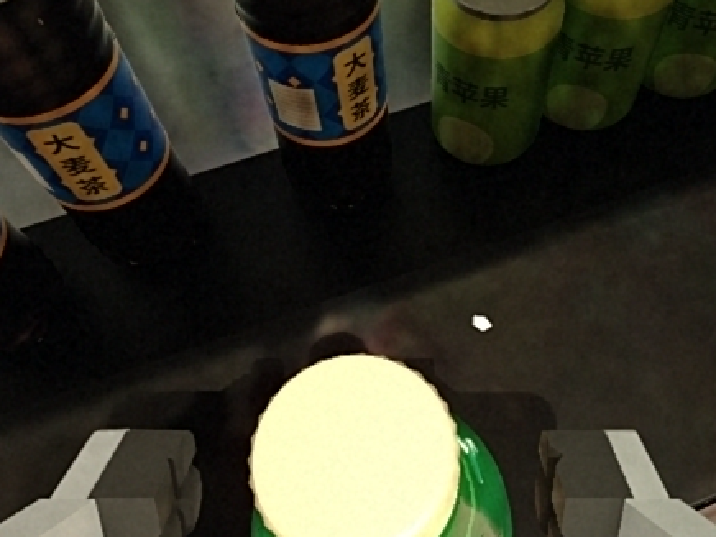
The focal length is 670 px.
Input: Depth comparison between the green can near [495, 27] and the surface at [703, 100]: which is farther? Reply in plain English.
Output: The surface at [703, 100] sits farther back.
Input: In terms of distance to the camera, which is greater: the blue label bottle near [50, 30] or the surface at [409, 257]? Reply in plain English.
Output: It's the surface at [409, 257].
Input: From this vantage point, how far off is the surface at [138, 304]? Reply in plain English.
Output: Close to 38.0 cm.
Input: Given the surface at [74, 490] and the surface at [27, 4], return the one farther from the camera. Reply in plain English.
Output: The surface at [27, 4].
Input: Pick the farther one: the surface at [463, 270] or the surface at [628, 432]. Reply in plain English.
Output: The surface at [463, 270] lies farther out.
